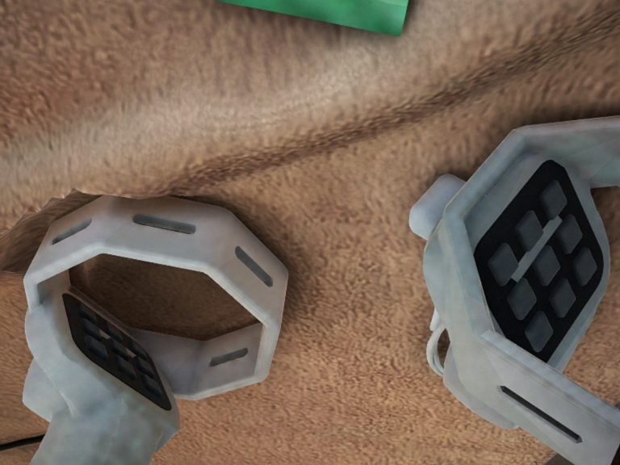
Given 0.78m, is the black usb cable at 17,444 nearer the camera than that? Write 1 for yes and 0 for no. 1
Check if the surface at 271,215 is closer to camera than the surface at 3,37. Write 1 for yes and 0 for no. 0
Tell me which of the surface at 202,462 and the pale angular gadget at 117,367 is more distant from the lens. surface at 202,462
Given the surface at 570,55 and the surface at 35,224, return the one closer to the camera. surface at 570,55
